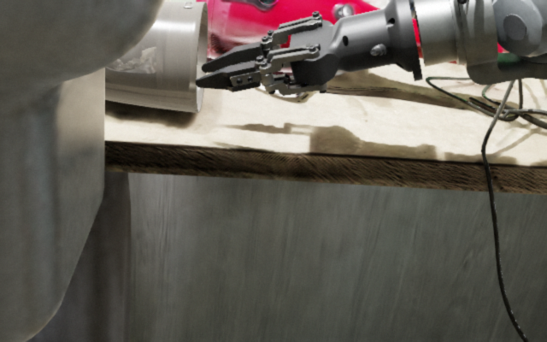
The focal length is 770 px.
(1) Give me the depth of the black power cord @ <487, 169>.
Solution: about 75.4 centimeters
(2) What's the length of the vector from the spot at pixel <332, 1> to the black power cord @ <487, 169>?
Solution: about 24.0 centimeters
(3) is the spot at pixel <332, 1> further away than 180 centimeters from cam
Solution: nope
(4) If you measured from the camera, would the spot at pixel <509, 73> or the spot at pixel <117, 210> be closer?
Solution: the spot at pixel <509, 73>
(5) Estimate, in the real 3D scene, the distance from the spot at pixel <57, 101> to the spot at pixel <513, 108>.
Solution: about 63.9 centimeters
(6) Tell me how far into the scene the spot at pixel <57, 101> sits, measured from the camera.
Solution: about 30.8 centimeters
